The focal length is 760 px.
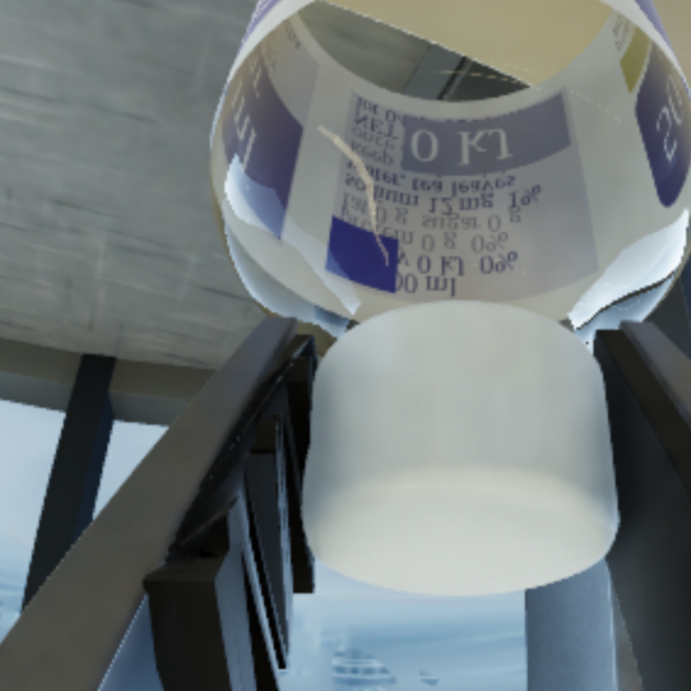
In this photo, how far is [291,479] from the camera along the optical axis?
0.064m

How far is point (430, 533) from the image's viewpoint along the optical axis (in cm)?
6.4

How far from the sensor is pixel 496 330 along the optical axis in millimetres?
64

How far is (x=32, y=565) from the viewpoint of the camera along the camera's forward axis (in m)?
1.528

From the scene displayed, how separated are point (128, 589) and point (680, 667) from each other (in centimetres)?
3.6

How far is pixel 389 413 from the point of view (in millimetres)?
61

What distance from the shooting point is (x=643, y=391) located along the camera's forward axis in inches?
2.42

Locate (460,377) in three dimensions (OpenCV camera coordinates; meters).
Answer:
(0.009, 0.003, 0.061)

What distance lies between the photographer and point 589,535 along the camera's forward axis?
0.062m

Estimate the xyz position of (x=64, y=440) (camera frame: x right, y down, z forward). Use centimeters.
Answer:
(-66.7, 20.8, 170.9)

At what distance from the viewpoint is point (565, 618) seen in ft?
1.949

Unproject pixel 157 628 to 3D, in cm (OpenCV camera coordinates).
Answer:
(-1.0, 1.5, 3.8)

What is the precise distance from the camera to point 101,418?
69.53 inches
